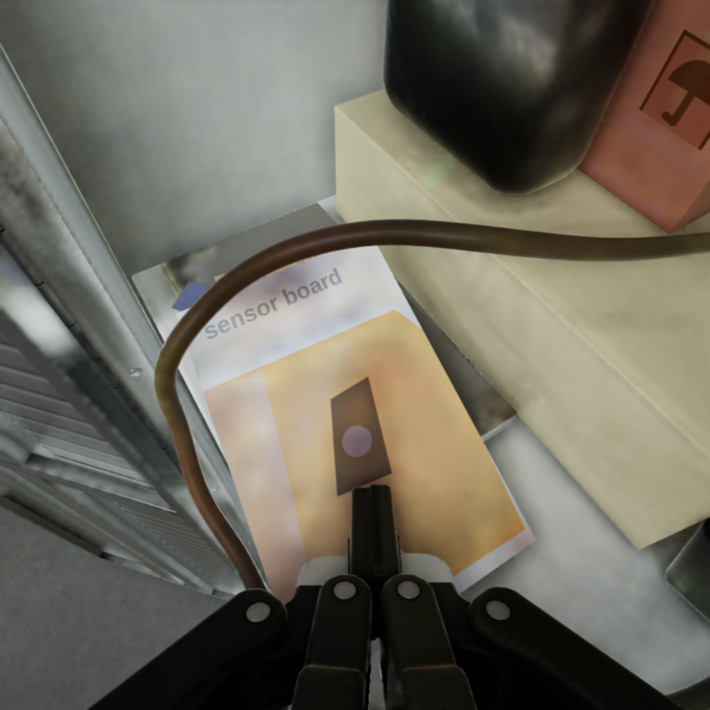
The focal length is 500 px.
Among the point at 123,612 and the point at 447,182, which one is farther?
the point at 123,612

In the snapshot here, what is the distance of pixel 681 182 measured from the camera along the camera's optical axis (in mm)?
172

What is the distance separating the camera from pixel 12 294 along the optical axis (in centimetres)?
17.6

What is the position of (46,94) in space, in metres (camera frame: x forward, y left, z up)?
(0.178, 0.111, 0.093)

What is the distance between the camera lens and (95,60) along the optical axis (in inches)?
7.03

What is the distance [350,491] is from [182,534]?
18.78 inches

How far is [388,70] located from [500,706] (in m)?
0.216

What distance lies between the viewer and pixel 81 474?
1.366 ft

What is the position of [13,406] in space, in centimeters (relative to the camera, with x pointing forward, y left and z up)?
(32.6, 22.4, -3.4)

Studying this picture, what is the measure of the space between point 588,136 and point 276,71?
0.439 ft

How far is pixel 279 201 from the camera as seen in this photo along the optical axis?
272 mm

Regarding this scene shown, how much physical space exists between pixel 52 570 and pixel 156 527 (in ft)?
2.345

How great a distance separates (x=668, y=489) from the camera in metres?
0.154

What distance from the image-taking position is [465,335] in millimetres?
219

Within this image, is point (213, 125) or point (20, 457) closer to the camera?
point (213, 125)

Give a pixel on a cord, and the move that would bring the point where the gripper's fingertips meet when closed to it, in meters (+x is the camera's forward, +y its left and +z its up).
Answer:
(479, 243), offset (-0.039, -0.024, 0.076)

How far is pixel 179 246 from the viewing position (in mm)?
257
